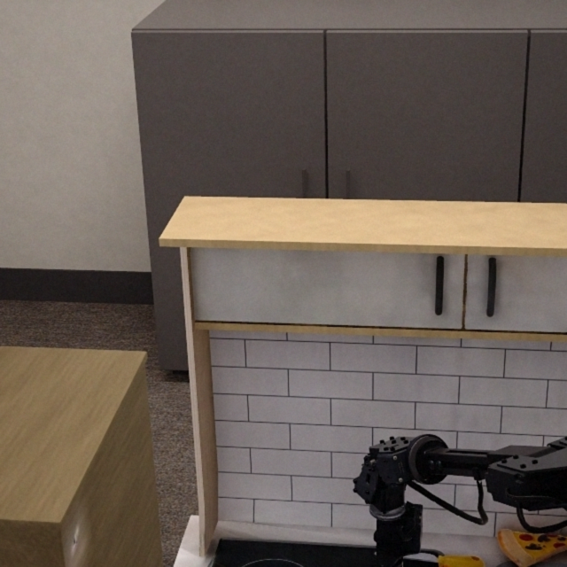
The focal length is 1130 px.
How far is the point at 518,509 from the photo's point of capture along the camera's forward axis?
957 millimetres

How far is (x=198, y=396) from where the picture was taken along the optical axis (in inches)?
49.75

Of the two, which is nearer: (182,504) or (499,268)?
(499,268)

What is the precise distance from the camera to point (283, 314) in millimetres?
1215

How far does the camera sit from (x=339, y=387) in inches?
51.69

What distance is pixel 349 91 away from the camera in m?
2.478

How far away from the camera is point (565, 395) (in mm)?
1277

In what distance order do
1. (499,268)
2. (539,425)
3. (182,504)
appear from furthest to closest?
1. (182,504)
2. (539,425)
3. (499,268)

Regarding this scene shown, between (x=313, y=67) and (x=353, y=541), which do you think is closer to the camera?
(x=353, y=541)

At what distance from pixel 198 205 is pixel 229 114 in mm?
1352

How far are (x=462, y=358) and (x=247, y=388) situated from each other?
0.832ft

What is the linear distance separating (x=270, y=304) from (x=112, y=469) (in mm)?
595

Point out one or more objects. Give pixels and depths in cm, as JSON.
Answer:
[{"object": "toy pizza slice", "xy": [532, 547], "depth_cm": 132.6}]

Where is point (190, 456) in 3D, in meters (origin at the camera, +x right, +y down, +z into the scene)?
(-0.210, 0.394, 2.560)

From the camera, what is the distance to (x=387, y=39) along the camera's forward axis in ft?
7.937

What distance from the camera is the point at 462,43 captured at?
240.2 cm

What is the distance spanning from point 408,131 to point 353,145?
127 millimetres

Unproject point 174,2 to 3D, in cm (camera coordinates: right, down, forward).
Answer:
(-26.7, -69.2, 276.9)
